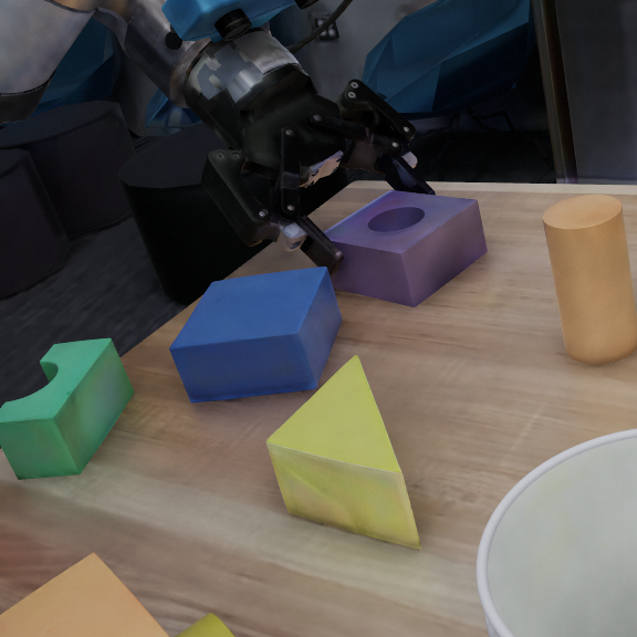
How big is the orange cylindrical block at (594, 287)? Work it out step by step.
Actual span: about 8.5 cm
Edges: (579, 195), (607, 363)
Span in pixels = sqrt((607 - 579)^2 + (363 - 195)^2) = 170 px
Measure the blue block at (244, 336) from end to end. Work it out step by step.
Actual span: about 10.1 cm
Edges: (170, 346), (340, 325)
Span in pixels = sqrt((340 - 170)^2 + (346 - 325)^2) = 171 px
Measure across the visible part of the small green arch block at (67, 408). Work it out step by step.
Actual span: about 8.5 cm
Edges: (14, 472), (116, 350)
Span in pixels = sqrt((116 - 14)^2 + (472 - 350)^2) = 159 px
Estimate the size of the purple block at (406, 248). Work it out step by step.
Actual span: about 9.7 cm
Edges: (330, 240), (480, 257)
Span in pixels = sqrt((480 - 330)^2 + (257 - 240)^2) = 151 px
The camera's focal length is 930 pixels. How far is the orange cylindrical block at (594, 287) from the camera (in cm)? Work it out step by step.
Depth = focal length * actual span / span in pixels = 930 * 8.5 / 170 = 46.5 cm
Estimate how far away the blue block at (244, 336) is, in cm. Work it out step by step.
Depth = focal length * actual span / span in pixels = 930 * 10.1 / 171 = 54.9 cm
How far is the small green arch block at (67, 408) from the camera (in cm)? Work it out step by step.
Depth = focal length * actual span / span in pixels = 930 * 8.5 / 159 = 49.7 cm
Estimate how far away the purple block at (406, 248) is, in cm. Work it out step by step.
Depth = focal length * actual span / span in pixels = 930 * 9.7 / 151 = 59.7 cm
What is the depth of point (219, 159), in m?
0.579
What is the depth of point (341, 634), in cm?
35.3
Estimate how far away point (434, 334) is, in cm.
53.2
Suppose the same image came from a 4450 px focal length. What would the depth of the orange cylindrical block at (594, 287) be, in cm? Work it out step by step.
Depth = focal length * actual span / span in pixels = 4450 * 8.5 / 170 = 222.5 cm
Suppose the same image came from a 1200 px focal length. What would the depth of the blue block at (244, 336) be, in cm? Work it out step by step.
Depth = focal length * actual span / span in pixels = 1200 * 10.1 / 171 = 70.9 cm
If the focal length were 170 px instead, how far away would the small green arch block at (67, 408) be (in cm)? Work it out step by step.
Depth = focal length * actual span / span in pixels = 170 * 8.5 / 159 = 9.1 cm
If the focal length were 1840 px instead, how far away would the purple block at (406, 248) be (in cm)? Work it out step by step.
Depth = focal length * actual span / span in pixels = 1840 * 9.7 / 151 = 118.2 cm
